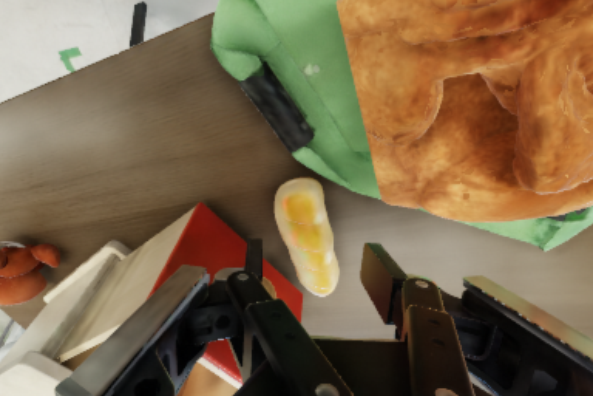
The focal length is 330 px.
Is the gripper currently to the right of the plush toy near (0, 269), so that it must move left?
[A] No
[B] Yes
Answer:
B
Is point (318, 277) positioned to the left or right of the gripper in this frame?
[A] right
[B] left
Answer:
A
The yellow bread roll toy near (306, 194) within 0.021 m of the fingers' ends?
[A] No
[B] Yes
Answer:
A
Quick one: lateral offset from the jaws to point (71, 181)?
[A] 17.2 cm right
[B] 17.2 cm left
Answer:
B
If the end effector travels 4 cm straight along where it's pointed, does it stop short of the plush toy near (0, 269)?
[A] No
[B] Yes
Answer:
B
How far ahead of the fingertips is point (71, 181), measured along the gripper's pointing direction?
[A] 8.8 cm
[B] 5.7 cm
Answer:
A
